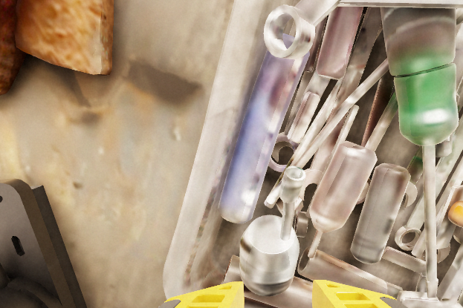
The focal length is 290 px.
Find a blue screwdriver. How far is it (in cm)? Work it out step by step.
Pixel: (241, 182)
Opposite edges: (240, 126), (276, 139)
Span in pixels = sqrt((276 - 240)**2 + (139 - 126)**2) = 38 px
Actual span ~ 2.1 cm
Distance = focal length * actual span / span in pixels = 290 * 2.1 / 38 = 16.0 cm
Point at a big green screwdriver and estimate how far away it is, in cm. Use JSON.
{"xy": [422, 60], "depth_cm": 13.0}
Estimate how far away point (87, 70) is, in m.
0.172
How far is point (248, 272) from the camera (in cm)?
16.9
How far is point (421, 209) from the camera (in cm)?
19.1
